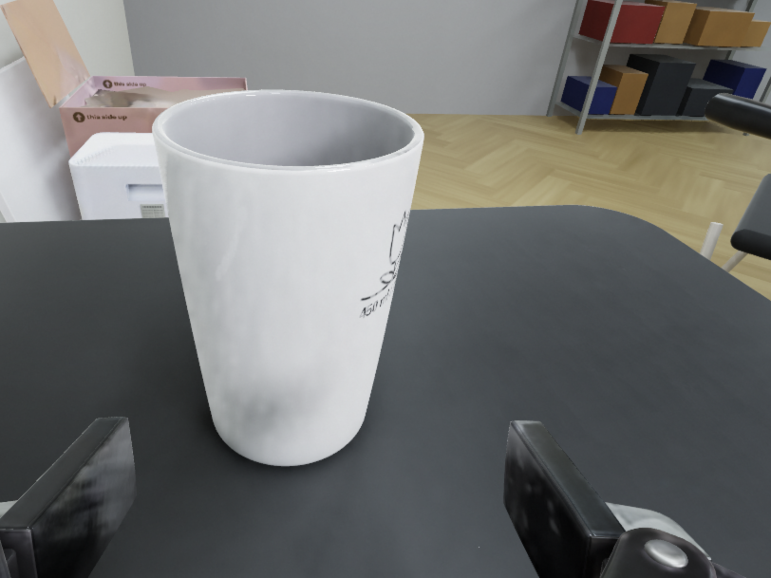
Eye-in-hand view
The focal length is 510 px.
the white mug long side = 141mm
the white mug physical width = 73mm
